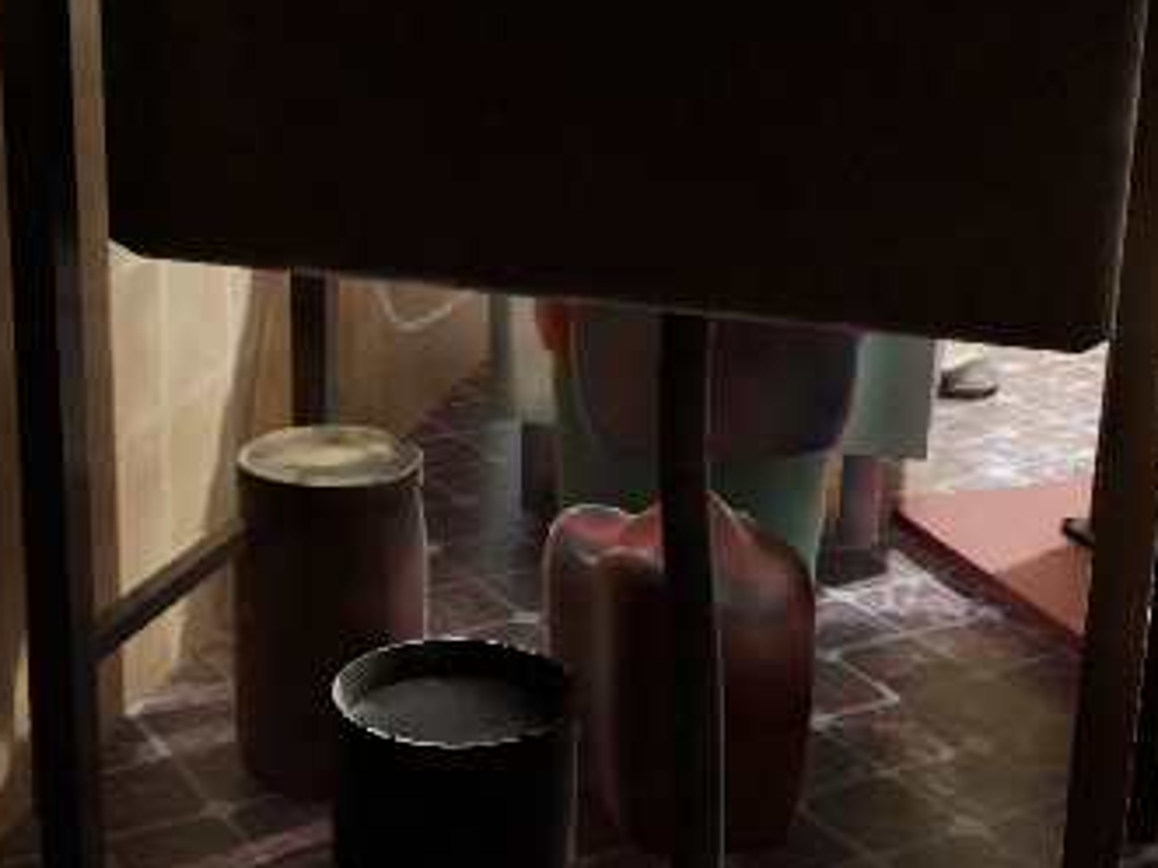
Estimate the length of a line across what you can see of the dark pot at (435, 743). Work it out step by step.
Physical size ≈ 18.4 cm
Edges: (332, 780), (576, 780)
Size in the image = 576 − 332 = 244 px
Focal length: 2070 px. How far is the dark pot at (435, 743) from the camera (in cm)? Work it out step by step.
Depth = focal length × physical size / size in the image = 2070 × 18.4 / 244 = 156.1 cm
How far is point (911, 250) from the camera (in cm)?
120.9
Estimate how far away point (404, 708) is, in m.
1.618
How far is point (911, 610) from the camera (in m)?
2.122
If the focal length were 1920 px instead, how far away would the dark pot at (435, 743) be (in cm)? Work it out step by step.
Depth = focal length × physical size / size in the image = 1920 × 18.4 / 244 = 144.8 cm
